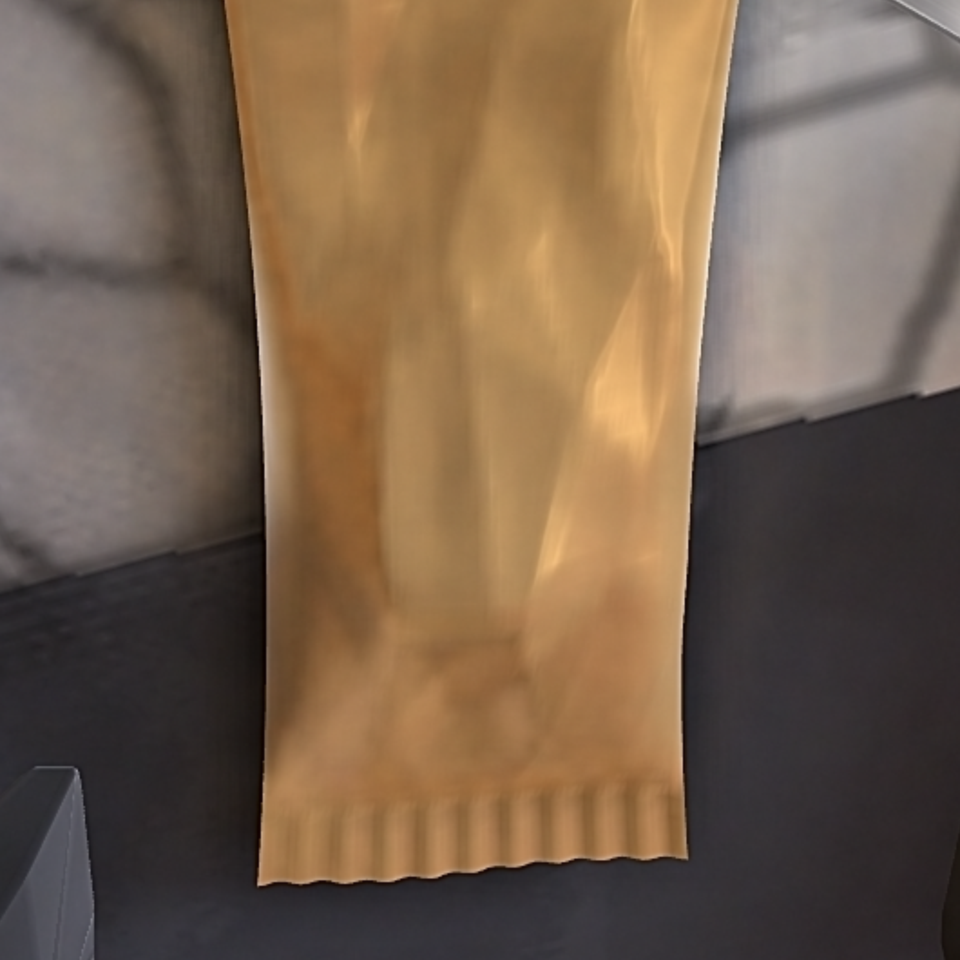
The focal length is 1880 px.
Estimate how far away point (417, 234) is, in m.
0.117
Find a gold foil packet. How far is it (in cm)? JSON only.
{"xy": [466, 471], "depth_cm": 12.1}
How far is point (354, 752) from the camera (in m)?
0.138
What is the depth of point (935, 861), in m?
0.158
